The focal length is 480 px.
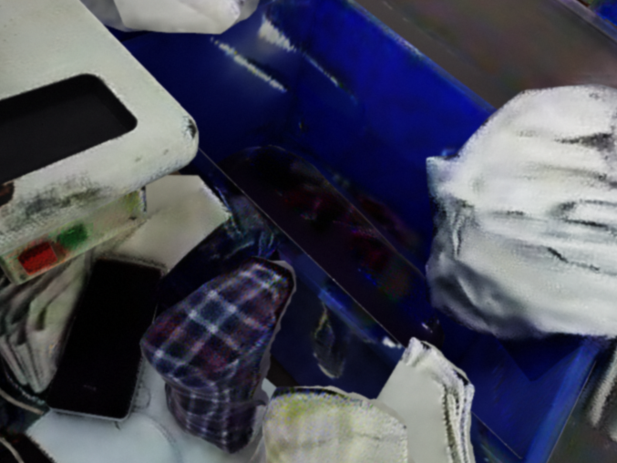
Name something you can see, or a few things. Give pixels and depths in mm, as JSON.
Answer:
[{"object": "black rectangular slab", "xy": [87, 359], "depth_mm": 480}, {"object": "red button", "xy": [40, 257], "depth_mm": 337}]

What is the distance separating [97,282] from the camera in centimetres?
52.1

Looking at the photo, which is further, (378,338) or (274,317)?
(378,338)

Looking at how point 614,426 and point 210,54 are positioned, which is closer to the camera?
point 614,426

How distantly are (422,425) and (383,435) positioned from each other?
0.186 metres

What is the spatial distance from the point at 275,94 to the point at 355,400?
1007 mm

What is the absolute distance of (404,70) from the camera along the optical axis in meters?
1.022

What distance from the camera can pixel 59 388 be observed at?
0.461 meters

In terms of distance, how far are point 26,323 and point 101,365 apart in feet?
0.263

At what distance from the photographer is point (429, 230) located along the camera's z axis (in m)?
1.187

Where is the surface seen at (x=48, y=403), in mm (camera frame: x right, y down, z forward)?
(-243, 160, 452)

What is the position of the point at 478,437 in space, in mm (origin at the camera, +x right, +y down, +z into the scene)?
(201, 244, 567)

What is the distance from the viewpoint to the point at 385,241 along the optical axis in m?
1.046

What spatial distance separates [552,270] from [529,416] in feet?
0.681

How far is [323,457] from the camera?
0.944 feet

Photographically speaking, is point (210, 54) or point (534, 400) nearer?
point (534, 400)

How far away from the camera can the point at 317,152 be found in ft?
4.379

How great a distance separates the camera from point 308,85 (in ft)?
4.045
